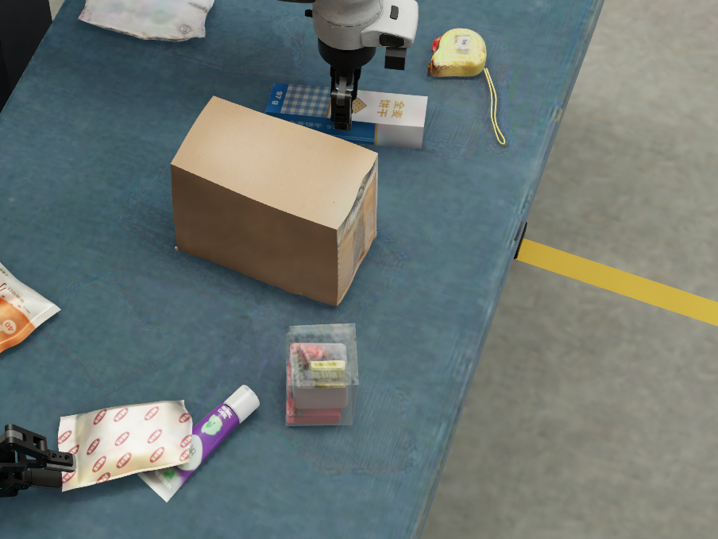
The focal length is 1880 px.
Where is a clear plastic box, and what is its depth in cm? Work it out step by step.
Position in the image: (313, 378)
Edges: (321, 324), (322, 425)
Size in pixels = √((322 − 321)² + (425 − 324)²) = 101 px
True size ≈ 12.6 cm
Depth = focal length × true size ÷ size in pixels = 1880 × 12.6 ÷ 101 = 234.5 cm
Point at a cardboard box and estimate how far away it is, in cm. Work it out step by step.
Position in the image: (225, 198)
Edges: (171, 161), (374, 238)
Size in pixels = √((374 − 171)² + (238 − 161)²) = 217 px
True size ≈ 28.4 cm
Depth = focal length × true size ÷ size in pixels = 1880 × 28.4 ÷ 217 = 246.0 cm
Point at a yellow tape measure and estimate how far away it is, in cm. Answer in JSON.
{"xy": [461, 57], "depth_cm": 256.9}
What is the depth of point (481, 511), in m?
3.056
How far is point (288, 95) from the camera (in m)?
2.508
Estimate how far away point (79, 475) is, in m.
2.204
